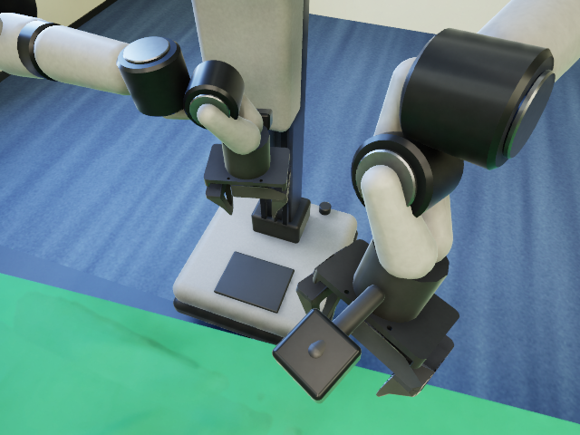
Is the gap between the camera and the spot at (x=118, y=188) smaller than 400 cm? Return a boolean. true
Is the gap between the camera and the spot at (x=280, y=19) smaller than 96 cm? Return a boolean. true
Is the gap between the camera and the spot at (x=477, y=430) smaller than 20 cm? Return a boolean. false
